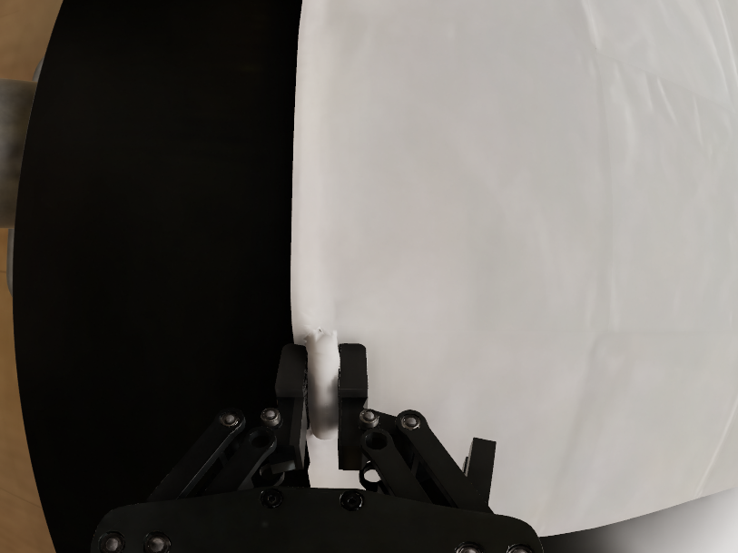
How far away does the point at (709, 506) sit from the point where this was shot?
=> about 6.1 inches
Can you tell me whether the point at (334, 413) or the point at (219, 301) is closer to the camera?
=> the point at (334, 413)
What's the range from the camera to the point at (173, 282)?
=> about 5.2 inches
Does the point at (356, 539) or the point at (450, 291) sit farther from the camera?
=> the point at (450, 291)
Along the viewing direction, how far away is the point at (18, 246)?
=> about 4.9 inches
